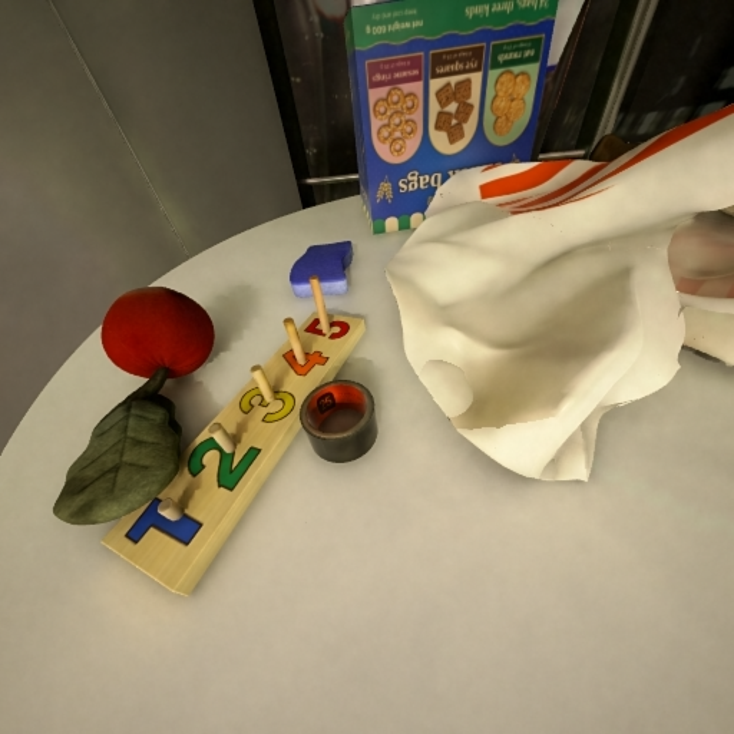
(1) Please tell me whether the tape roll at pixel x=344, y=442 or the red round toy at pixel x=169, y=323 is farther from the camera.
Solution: The red round toy
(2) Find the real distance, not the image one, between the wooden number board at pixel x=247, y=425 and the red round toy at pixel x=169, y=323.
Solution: 100 millimetres
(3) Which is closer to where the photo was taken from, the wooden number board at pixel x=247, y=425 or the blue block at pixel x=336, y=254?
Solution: The wooden number board
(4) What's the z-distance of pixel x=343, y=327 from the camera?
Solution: 255 millimetres
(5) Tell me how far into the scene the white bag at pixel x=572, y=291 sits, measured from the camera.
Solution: 175 millimetres
